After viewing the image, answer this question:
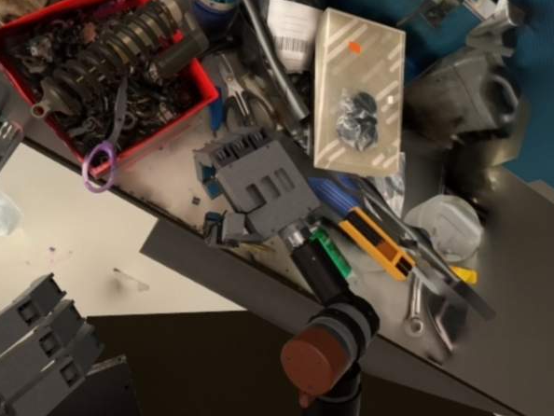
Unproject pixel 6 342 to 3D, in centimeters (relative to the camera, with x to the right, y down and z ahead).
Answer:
(-21.8, 10.9, 32.7)

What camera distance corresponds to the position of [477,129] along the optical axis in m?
0.819

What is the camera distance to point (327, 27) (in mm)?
710

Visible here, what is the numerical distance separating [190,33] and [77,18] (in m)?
0.169

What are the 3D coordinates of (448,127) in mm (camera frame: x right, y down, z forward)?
(311, -146, 810)

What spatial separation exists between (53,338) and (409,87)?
729 millimetres

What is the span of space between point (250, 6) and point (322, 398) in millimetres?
590

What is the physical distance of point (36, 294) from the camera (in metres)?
0.370

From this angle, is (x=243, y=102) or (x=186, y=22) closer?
(x=186, y=22)

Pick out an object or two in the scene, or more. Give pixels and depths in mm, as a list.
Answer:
- red parts tray (86, 2): 594 mm
- coil shock absorber (173, 6): 593 mm
- ring spanner (415, 305): 848 mm
- grey jerrycan (458, 114): 795 mm
- beige striped box (377, 48): 736 mm

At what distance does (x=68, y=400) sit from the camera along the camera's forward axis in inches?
37.81

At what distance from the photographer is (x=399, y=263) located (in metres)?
0.768

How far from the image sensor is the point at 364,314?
55.0 cm

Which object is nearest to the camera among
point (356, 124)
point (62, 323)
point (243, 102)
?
point (62, 323)

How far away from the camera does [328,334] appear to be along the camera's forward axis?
49.1 centimetres

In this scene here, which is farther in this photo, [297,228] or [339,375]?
[297,228]

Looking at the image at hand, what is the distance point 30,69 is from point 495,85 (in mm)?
749

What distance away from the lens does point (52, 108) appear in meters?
0.550
